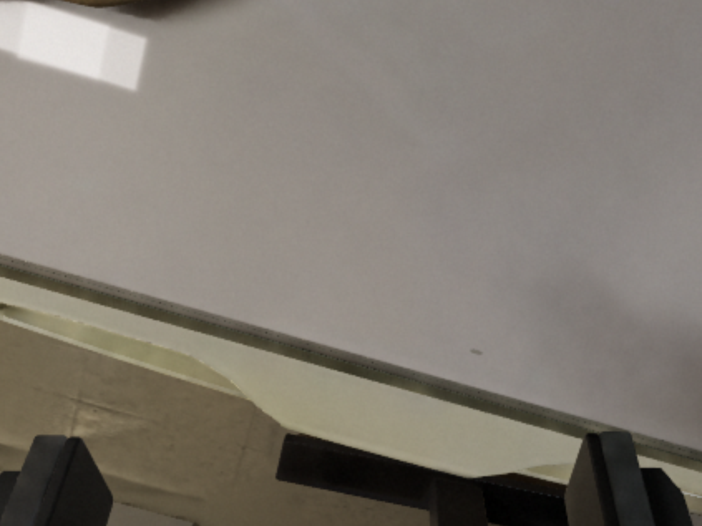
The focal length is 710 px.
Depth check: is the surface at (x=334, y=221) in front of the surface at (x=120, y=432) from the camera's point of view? Yes
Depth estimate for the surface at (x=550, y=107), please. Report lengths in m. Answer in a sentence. Along the camera's viewing axis, the surface at (x=550, y=107) is 0.308 m out.
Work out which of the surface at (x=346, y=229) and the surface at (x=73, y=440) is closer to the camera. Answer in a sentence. Out of the surface at (x=346, y=229) and the surface at (x=73, y=440), closest to the camera is the surface at (x=73, y=440).
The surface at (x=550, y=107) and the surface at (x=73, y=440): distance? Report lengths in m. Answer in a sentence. Measured point to point, the surface at (x=550, y=107) and the surface at (x=73, y=440) are 0.254 m apart.
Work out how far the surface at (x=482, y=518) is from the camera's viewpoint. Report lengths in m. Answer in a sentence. The depth of the surface at (x=482, y=518) is 1.111 m.
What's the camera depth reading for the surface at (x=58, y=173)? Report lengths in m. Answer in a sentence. The surface at (x=58, y=173) has a depth from the camera of 0.333 m.
